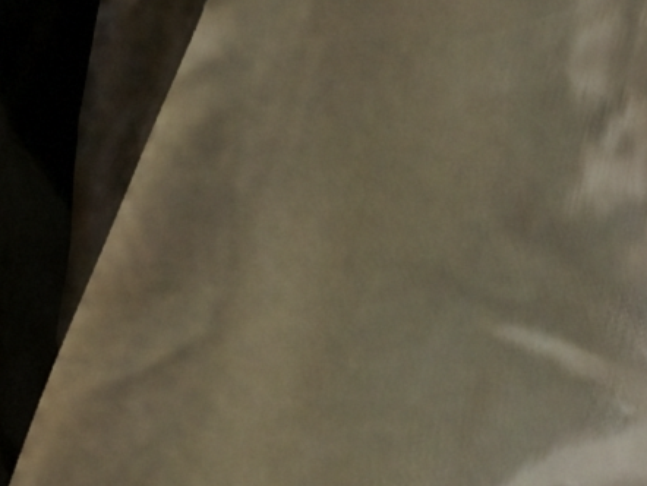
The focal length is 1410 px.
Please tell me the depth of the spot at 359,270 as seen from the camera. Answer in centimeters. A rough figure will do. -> It's roughly 22 centimeters from the lens.
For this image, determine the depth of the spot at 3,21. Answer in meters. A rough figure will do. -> I'd estimate 0.39 meters.
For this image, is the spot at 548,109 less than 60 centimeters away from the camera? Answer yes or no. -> Yes
